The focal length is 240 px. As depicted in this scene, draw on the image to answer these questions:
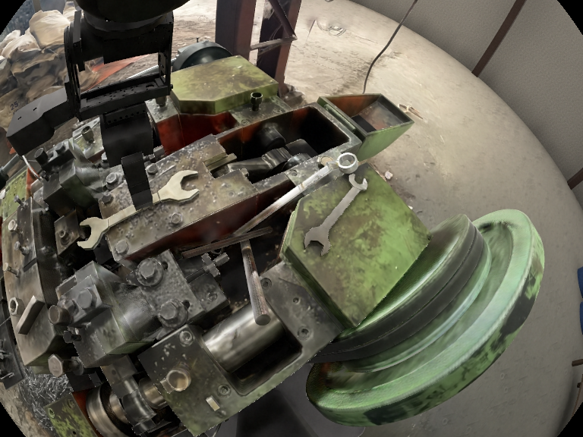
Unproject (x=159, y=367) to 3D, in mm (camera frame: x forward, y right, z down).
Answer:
(234, -173, 196)

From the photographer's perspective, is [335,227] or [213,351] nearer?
[213,351]

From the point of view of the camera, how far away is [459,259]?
24.1 cm

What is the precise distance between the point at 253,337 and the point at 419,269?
0.252 m

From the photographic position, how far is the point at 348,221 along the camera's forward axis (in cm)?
35.2

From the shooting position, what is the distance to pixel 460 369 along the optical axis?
0.474ft

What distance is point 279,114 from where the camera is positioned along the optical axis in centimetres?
49.2

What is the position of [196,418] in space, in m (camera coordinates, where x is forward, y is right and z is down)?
(0.212, -0.122, 0.258)

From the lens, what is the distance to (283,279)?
1.075 feet

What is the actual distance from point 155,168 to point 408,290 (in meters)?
0.431

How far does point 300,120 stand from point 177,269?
44.8cm

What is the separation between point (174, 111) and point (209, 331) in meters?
0.446

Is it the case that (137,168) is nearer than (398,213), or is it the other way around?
(137,168)

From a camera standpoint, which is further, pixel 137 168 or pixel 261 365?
pixel 261 365

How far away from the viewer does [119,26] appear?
0.093 meters

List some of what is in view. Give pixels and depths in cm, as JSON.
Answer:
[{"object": "long metal rod", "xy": [263, 314], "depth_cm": 22.7}, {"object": "grey steel ring spanner", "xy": [306, 183], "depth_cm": 38.9}, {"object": "large open-end wrench", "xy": [168, 190], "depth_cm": 34.1}, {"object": "rusty metal rod", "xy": [244, 236], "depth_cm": 40.3}, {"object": "rectangular steel bar", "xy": [37, 306], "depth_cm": 17.3}]

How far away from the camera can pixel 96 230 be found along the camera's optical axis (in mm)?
285

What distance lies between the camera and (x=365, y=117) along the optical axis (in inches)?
29.17
